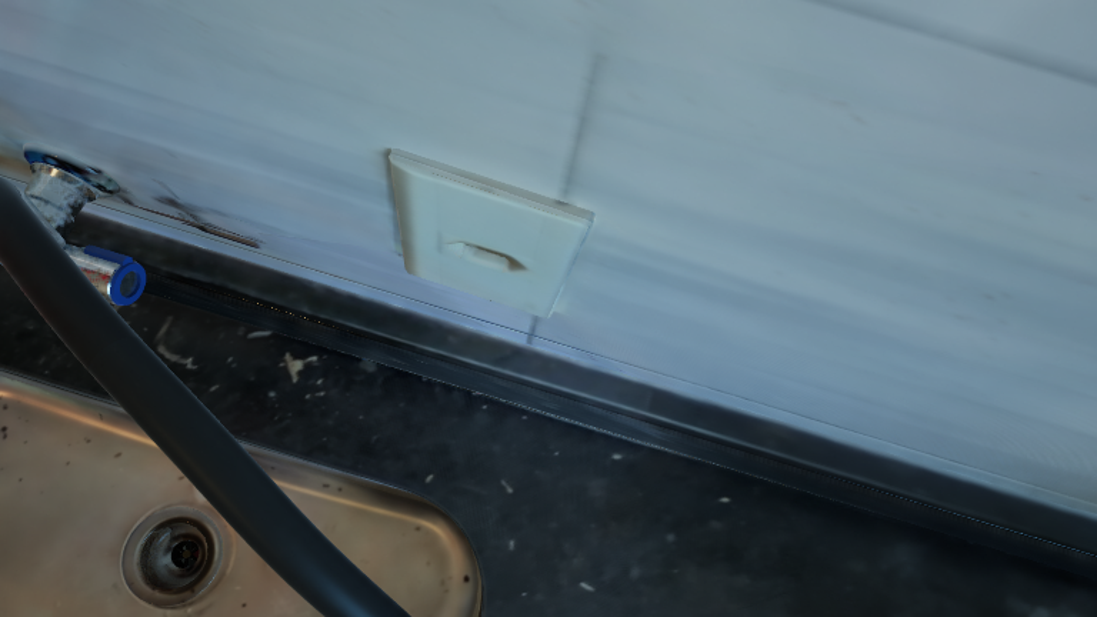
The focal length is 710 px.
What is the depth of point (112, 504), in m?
0.68
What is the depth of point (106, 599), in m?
0.66
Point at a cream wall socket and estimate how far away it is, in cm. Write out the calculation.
Pixel: (522, 244)
Edges: (395, 208), (573, 266)
Size in pixels = sqrt((573 - 395)^2 + (266 - 208)^2) = 187 px
Physical size: about 8.1 cm
Depth = focal length * physical size / size in pixels = 710 * 8.1 / 187 = 30.8 cm
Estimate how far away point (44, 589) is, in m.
0.65
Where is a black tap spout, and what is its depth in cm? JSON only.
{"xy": [146, 379], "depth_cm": 25.1}
